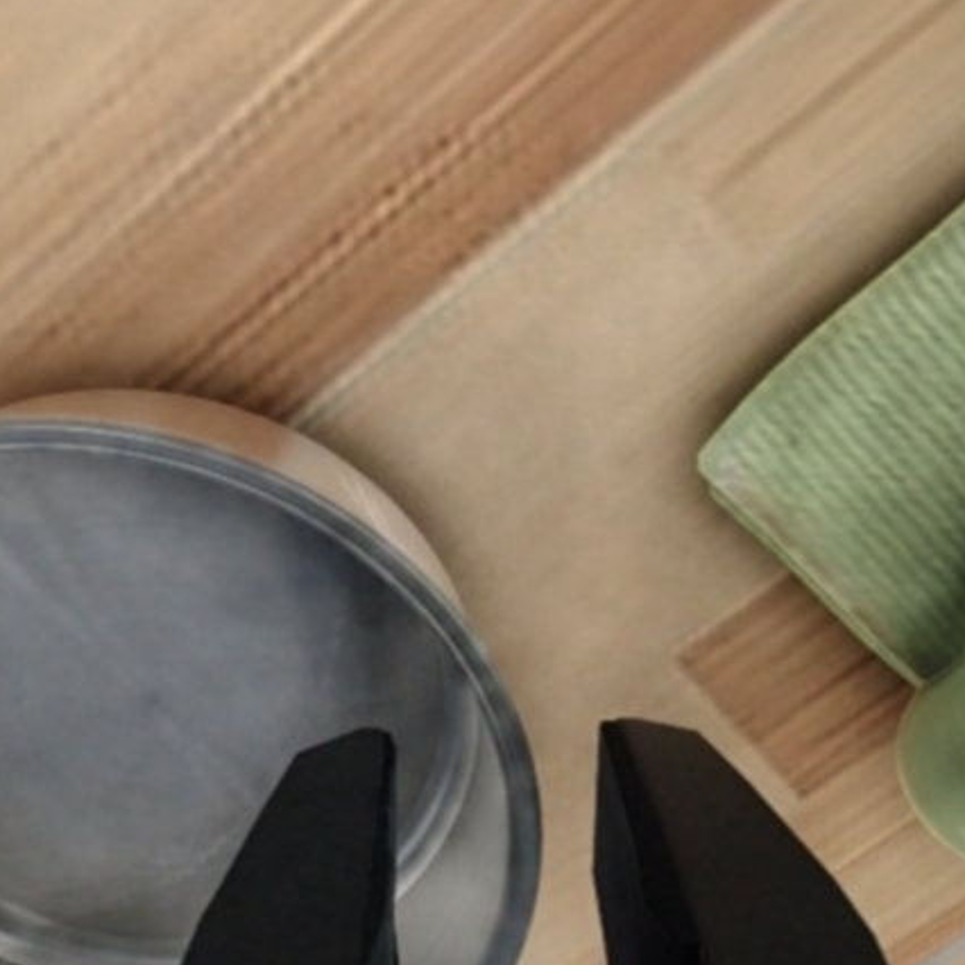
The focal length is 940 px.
For alignment with the spot at (3, 866), what lateral step should the arm take? Answer: 6.8 centimetres left.
Which of the spot at (134, 603) or the spot at (963, 329) is nearest the gripper's fingertips? Answer: The spot at (134, 603).
how far ahead along the gripper direction is the spot at (3, 866) Answer: 1.3 centimetres.
